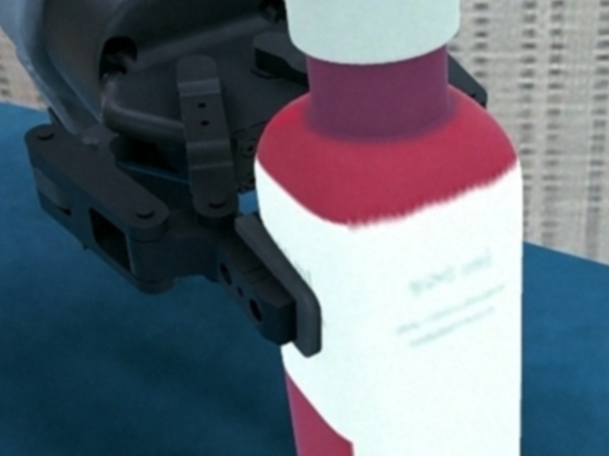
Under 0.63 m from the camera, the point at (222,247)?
yes

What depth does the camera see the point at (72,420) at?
0.404 m

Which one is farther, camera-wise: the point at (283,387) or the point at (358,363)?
the point at (283,387)

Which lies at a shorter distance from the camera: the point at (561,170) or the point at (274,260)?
the point at (274,260)

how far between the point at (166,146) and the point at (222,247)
0.052 m

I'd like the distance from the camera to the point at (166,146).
0.309 m

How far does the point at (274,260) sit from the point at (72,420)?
0.177 m

